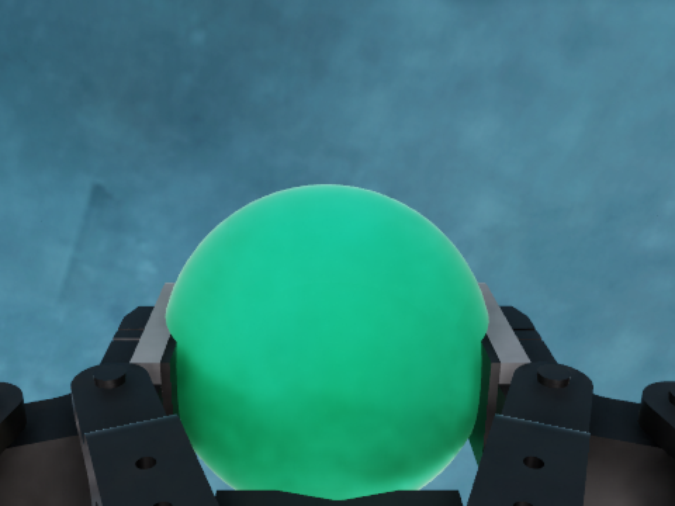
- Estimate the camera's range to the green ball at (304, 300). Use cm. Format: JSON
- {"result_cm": 12.3}
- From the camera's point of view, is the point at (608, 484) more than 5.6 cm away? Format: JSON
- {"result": true}
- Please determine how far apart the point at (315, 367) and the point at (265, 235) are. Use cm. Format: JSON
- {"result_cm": 2.5}
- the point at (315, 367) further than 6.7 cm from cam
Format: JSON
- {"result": true}
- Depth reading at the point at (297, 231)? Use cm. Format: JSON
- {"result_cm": 13.1}
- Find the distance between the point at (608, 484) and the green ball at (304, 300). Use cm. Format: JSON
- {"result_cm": 5.4}
